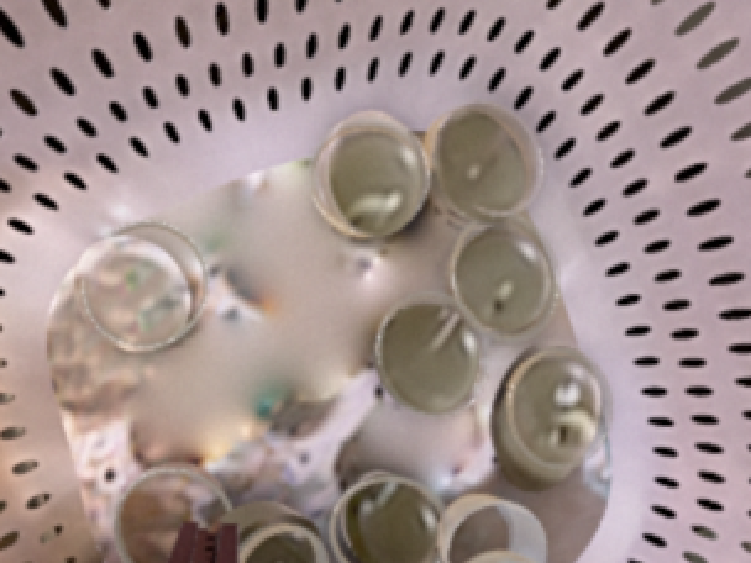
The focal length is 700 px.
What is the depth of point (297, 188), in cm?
26.0
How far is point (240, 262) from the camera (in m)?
0.255
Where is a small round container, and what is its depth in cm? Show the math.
Pixel: (418, 364)
Opposite edges: (388, 311), (476, 399)
Apparent span = sqrt((476 - 388)^2 + (399 - 311)^2) = 124 px
Actual span: about 4.5 cm
Distance = focal length * actual span / apparent span = 700 * 4.5 / 124 = 25.4 cm
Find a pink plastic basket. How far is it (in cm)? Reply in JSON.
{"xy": [268, 379], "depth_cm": 25.3}
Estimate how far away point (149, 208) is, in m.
0.253
